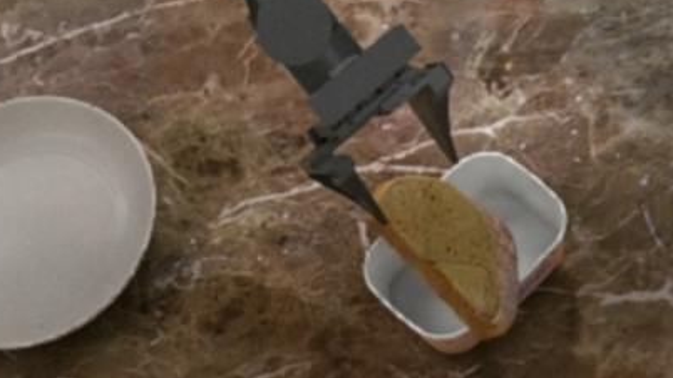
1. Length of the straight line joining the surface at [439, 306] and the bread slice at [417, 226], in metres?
My estimate is 0.09 m.
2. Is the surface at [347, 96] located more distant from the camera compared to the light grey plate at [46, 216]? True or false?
False
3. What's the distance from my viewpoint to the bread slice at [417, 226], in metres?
The depth is 1.95 m.
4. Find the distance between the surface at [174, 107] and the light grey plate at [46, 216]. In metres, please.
Approximately 0.15 m.
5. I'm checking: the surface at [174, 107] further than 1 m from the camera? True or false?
True
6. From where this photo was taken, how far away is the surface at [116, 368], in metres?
Somewhere near 2.05 m.
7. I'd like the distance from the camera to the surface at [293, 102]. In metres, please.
2.13 m.
